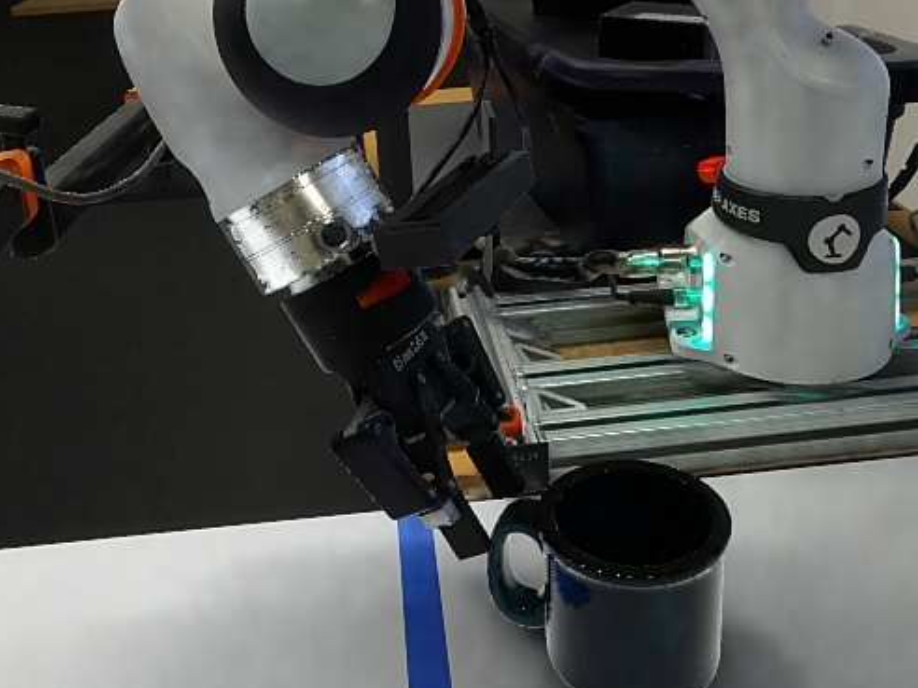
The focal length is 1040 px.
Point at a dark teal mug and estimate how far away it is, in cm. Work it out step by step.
Position in the image: (598, 547)
Edges: (486, 571), (721, 594)
Size in pixels = √((721 − 486)² + (594 − 571)²) = 236 px
True size ≈ 13.0 cm
Distance = focal length × true size ÷ size in pixels = 1040 × 13.0 ÷ 236 = 57.3 cm
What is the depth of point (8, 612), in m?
0.648
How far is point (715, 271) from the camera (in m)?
0.771
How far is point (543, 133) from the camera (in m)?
1.144
